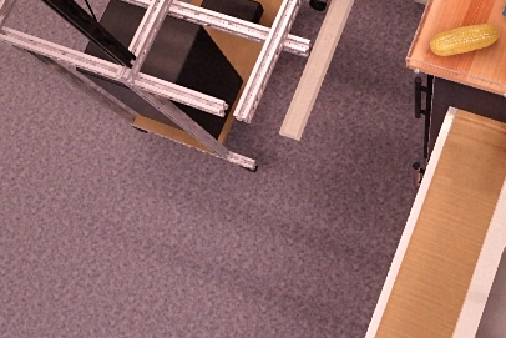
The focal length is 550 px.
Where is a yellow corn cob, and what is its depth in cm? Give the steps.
Position in the image: (461, 41)
Edge pixels: (431, 47), (499, 30)
Span in pixels = √((499 - 431)² + (47 - 30)²) = 70 px
Physical span ≈ 8.9 cm
Depth = focal length · physical span / span in pixels = 550 · 8.9 / 70 = 69.9 cm
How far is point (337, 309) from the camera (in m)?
1.198
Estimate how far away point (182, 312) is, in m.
1.247
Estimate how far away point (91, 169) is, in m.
1.369
